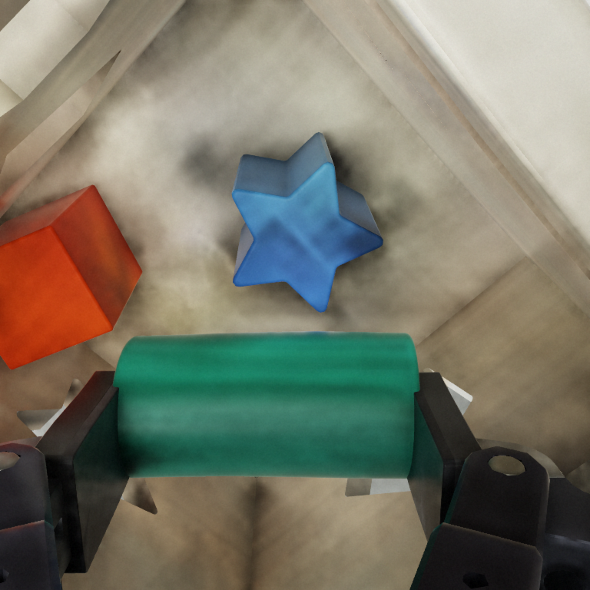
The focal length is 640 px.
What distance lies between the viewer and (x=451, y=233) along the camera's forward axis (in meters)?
0.192

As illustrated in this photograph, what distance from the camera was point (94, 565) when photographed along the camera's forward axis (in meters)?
0.148

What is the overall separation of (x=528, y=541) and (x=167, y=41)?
0.147 m

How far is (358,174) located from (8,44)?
0.353 feet

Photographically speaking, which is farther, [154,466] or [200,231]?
[200,231]

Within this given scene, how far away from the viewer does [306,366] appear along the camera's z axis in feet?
0.414

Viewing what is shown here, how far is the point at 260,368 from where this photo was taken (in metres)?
0.126

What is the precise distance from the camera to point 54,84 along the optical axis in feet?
0.349

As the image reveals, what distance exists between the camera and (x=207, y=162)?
0.181 meters

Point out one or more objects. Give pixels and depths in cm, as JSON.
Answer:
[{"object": "blue star", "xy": [299, 247], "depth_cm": 15.0}, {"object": "green cylinder", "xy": [310, 389], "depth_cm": 12.4}, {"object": "red block", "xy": [80, 263], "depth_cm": 15.5}]

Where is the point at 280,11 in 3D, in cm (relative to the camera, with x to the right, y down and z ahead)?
(-0.4, -7.4, 16.5)

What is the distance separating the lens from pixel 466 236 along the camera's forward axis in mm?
192

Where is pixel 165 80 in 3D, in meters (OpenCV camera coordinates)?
(-0.035, -0.058, 0.172)

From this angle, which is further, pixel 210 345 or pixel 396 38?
pixel 210 345

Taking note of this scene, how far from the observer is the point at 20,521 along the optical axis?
7.8cm

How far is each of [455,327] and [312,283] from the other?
2.51 inches

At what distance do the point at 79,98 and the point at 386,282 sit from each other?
0.332 feet

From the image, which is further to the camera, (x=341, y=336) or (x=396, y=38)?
(x=341, y=336)
